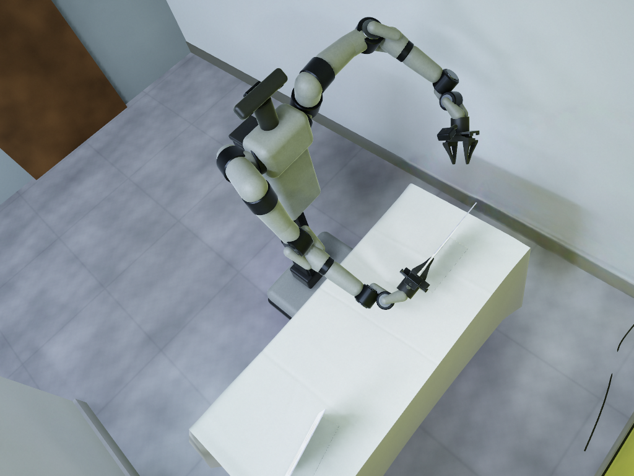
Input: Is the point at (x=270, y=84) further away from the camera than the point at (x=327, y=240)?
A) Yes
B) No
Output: B
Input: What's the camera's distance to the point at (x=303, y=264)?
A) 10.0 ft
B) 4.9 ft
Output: B
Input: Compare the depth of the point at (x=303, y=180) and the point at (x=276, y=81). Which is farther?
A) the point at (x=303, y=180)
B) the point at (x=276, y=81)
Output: A
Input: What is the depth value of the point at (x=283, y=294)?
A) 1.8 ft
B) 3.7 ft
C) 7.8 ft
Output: C
